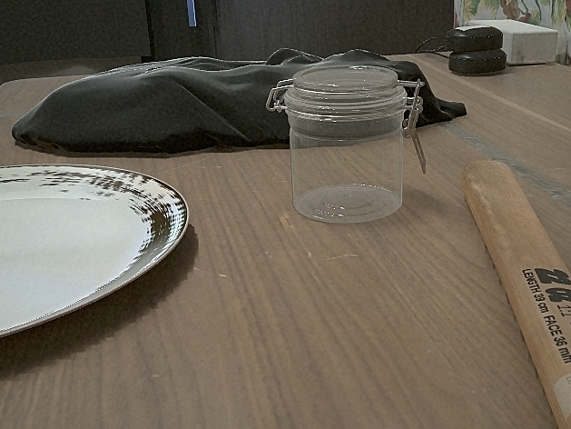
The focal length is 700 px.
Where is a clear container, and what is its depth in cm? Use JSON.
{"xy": [334, 103], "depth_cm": 42.2}
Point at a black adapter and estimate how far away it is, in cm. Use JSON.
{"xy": [482, 66], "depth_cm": 88.4}
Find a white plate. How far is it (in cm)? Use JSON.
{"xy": [22, 268], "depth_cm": 39.3}
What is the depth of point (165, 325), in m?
0.338
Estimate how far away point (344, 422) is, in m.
0.269
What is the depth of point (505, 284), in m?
0.340
